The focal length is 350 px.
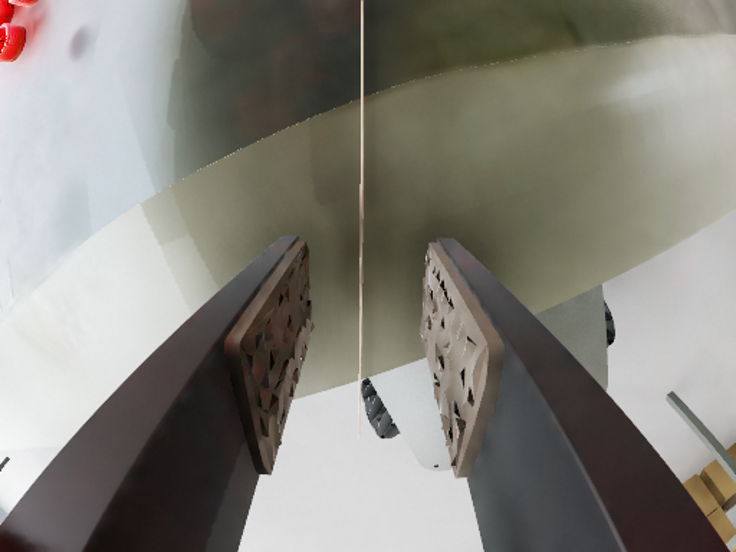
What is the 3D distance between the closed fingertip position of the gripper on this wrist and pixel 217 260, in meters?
0.04

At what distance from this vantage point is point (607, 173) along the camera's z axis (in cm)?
7.8

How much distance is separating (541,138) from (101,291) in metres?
0.14

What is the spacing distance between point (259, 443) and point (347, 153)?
0.06 metres

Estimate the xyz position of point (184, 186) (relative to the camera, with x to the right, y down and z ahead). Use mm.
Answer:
(-49, -24, 81)

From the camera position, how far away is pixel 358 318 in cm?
9.4

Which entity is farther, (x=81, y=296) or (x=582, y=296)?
(x=582, y=296)

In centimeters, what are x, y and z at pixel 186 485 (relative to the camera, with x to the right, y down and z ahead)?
(-1.7, 1.9, 2.5)

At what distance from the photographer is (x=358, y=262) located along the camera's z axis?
0.09m

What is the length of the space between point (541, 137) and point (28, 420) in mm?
290

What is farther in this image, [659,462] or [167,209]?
[167,209]

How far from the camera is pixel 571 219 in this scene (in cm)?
8.3

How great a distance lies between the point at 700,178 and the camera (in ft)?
0.25

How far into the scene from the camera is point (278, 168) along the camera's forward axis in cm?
8.0

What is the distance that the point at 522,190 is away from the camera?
81mm

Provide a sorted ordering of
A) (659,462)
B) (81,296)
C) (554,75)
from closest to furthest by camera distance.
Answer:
(659,462) < (554,75) < (81,296)

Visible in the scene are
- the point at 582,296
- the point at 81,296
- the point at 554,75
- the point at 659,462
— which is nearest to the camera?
the point at 659,462

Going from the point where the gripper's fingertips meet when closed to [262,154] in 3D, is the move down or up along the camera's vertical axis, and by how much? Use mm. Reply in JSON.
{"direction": "up", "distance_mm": 33}

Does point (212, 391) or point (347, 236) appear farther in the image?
point (347, 236)

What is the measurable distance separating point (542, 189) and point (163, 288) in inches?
4.36

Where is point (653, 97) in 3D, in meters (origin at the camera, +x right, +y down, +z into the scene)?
(0.085, -0.053, 0.069)

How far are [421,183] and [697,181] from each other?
0.326 ft

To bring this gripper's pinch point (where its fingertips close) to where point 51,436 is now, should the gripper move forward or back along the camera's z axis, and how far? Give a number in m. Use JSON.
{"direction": "forward", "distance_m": 0.047}

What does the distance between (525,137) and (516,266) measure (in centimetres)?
3.4

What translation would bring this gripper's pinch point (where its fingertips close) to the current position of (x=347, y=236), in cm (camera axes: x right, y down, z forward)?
(-0.5, -1.3, 0.3)

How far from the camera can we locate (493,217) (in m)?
0.08

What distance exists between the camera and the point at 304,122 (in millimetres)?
76
